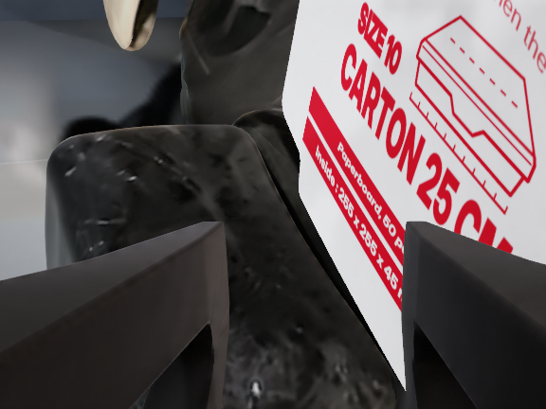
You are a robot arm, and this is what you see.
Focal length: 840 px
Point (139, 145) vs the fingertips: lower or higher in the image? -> Point (139, 145) is higher in the image.
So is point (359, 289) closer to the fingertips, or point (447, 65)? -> The hand is nearer to either point (359, 289) or point (447, 65), and that one is point (447, 65).
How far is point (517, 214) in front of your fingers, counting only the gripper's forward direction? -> Only counting the approach direction, point (517, 214) is forward of the fingertip plane by 0.224 m.
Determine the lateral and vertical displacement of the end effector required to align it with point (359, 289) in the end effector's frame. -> Aligning the claw with point (359, 289) in the tool frame takes 0.019 m to the right and 0.210 m down.
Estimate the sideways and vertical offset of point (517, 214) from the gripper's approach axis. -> The alignment correction needed for point (517, 214) in the gripper frame is 0.080 m to the right and 0.106 m down.
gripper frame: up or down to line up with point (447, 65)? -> To aim directly at point (447, 65), the end effector must shift, in its own frame, down.
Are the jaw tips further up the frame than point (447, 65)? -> No.
